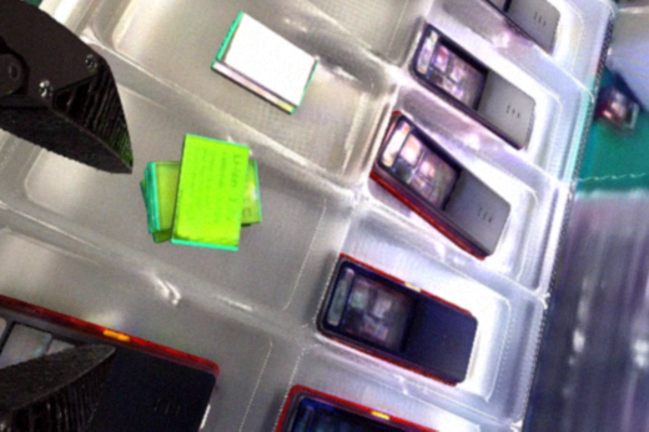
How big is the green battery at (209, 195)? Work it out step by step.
Real size: about 5.6 cm
Endpoints: (203, 247), (217, 140)
Size in the image = sqrt((217 - 203)^2 + (247 - 140)^2) = 108 px
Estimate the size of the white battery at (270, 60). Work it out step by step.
Real size: about 5.5 cm
Endpoints: (227, 35), (308, 83)
Size in the image = sqrt((308 - 227)^2 + (83 - 35)^2) = 94 px
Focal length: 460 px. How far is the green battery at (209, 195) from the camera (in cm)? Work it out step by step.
Distance = focal length * real size / size in the image = 460 * 5.6 / 108 = 23.9 cm
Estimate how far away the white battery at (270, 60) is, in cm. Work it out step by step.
Distance = focal length * real size / size in the image = 460 * 5.5 / 94 = 26.9 cm
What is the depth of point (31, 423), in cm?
12.0
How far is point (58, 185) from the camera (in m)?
0.236
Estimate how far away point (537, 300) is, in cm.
33.7
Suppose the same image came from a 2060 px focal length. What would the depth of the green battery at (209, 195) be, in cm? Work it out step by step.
Distance = focal length * real size / size in the image = 2060 * 5.6 / 108 = 106.8 cm
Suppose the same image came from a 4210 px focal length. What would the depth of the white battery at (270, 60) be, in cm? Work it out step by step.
Distance = focal length * real size / size in the image = 4210 * 5.5 / 94 = 246.3 cm
